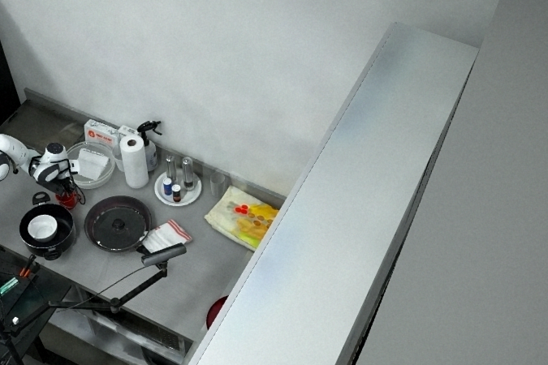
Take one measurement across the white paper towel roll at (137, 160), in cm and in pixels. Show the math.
Actual span: about 11.0 cm
Edges: (122, 162), (146, 159)
Span in the image = sqrt((146 - 122)^2 + (162 - 159)^2) = 24 px
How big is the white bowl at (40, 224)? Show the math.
Actual span: about 13.6 cm
Edges: (33, 238), (53, 218)
Span in the image = sqrt((53 - 33)^2 + (238 - 218)^2) = 28 px
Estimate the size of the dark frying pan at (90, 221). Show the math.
Actual span: about 30.8 cm
Edges: (84, 221), (150, 226)
Span in the image = sqrt((150 - 84)^2 + (226 - 221)^2) = 66 px
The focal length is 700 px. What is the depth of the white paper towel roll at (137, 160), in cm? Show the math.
Depth = focal length * actual span / span in the image = 700 * 11.0 / 24 = 320.8 cm
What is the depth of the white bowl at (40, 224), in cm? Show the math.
Depth = focal length * actual span / span in the image = 700 * 13.6 / 28 = 340.0 cm
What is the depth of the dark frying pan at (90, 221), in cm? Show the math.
Depth = focal length * actual span / span in the image = 700 * 30.8 / 66 = 326.7 cm
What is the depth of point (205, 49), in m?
2.814
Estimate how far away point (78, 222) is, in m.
3.314
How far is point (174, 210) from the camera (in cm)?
336.4
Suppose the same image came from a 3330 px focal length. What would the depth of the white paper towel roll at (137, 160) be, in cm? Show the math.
Depth = focal length * actual span / span in the image = 3330 * 11.0 / 24 = 1526.2 cm
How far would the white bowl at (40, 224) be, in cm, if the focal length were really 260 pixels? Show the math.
Depth = focal length * actual span / span in the image = 260 * 13.6 / 28 = 126.3 cm
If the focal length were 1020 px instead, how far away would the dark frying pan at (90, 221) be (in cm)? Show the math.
Depth = focal length * actual span / span in the image = 1020 * 30.8 / 66 = 476.0 cm
